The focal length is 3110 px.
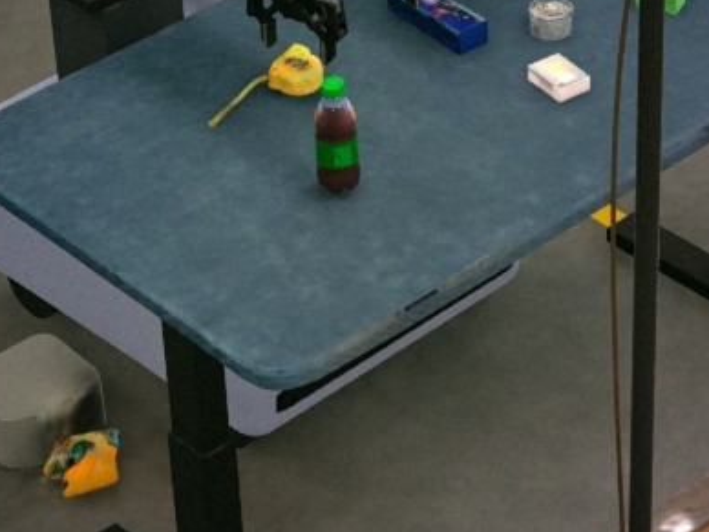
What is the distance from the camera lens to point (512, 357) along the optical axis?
196.13 inches

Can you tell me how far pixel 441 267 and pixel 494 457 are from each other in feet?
3.05

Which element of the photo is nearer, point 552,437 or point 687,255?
point 552,437

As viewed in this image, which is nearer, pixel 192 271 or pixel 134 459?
pixel 192 271

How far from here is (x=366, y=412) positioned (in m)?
4.89

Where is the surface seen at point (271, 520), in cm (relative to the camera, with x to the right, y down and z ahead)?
(-12.5, 38.3, 469.0)

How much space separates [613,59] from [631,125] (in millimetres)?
163

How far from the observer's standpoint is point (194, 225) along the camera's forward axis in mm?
4002

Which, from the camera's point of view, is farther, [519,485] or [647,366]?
[519,485]

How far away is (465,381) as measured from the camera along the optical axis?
493.8cm

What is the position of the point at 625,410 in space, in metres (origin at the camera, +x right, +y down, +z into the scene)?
(0.424, 0.226, 4.863)

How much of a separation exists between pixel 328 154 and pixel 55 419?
969 millimetres

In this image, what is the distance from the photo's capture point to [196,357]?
13.531 ft

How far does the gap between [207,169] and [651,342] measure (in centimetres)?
129.2

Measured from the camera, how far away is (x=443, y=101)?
4.21 m

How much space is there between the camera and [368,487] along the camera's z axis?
15.556 ft

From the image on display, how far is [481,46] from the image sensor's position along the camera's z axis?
169.88 inches
